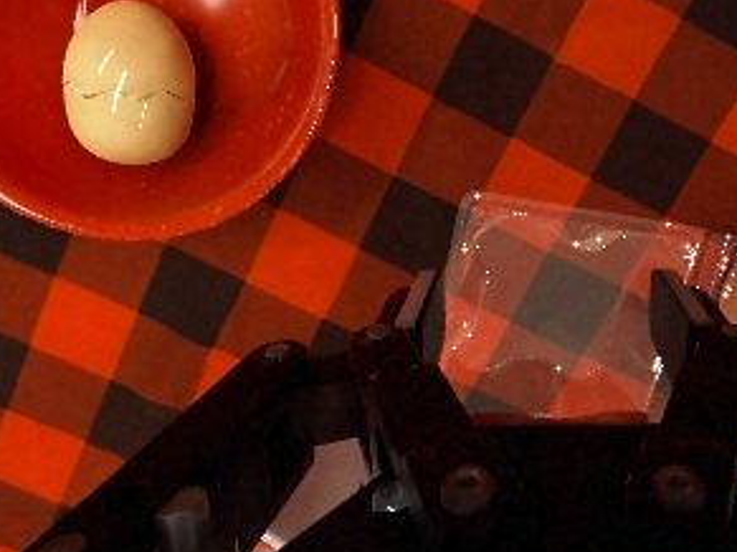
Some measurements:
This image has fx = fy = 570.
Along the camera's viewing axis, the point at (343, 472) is 0.27 metres out.
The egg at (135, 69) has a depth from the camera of 0.24 metres.
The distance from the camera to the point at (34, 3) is 0.27 metres.
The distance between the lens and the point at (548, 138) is 0.24 metres.
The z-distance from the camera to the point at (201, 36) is 0.27 metres.
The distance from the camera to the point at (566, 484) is 0.08 metres.
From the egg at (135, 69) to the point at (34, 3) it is 0.07 metres.
